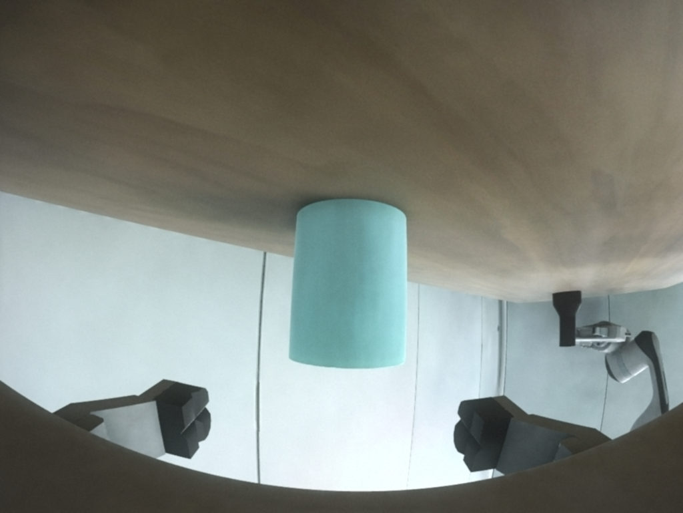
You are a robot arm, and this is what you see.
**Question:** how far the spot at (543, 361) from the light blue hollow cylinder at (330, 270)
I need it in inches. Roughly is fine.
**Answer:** approx 43 in

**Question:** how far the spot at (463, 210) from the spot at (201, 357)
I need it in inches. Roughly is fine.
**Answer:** approx 11 in

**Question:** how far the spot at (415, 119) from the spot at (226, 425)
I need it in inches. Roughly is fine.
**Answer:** approx 13 in

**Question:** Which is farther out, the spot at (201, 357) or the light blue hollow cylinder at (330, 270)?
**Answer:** the spot at (201, 357)

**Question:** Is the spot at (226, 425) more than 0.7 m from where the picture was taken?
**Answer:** no

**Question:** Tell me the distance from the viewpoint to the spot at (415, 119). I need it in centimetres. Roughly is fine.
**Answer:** Maybe 8 cm.

